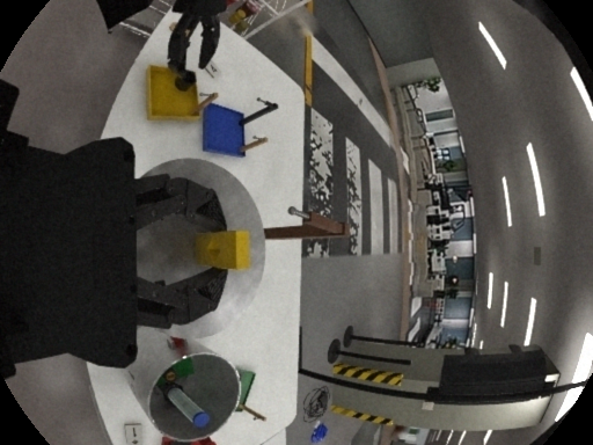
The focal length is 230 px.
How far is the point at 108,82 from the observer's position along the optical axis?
73.3 cm

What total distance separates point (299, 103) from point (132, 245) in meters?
0.845

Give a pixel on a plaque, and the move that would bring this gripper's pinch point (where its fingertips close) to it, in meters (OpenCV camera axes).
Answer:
(139, 427), offset (-0.228, 0.364, 0.029)

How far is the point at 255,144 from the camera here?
49.4 cm

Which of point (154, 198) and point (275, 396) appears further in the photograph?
point (275, 396)

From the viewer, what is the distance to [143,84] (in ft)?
1.056

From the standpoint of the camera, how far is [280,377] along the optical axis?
586 millimetres

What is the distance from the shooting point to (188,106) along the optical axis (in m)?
0.406

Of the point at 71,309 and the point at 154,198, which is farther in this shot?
the point at 154,198

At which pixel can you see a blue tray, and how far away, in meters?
(214, 133), 0.465 meters

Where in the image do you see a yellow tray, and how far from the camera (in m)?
[170, 93], 0.369 m

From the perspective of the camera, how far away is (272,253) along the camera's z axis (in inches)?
24.07

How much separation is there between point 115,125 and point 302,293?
6.261 ft

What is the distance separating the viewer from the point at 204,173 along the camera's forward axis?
215 millimetres

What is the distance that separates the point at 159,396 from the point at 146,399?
0.177 meters

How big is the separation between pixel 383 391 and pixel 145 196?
1.520 meters

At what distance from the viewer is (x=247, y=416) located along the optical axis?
457 mm

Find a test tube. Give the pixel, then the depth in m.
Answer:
(191, 413), 0.234 m

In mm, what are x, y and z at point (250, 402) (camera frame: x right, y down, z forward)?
(-124, 487, 477)

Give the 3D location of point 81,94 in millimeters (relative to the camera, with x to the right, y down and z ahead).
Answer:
(-1035, -617, 624)

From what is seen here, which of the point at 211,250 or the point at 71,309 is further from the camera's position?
the point at 211,250

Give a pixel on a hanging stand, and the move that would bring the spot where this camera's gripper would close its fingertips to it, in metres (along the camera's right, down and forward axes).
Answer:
(301, 231), offset (0.079, -0.010, 0.200)
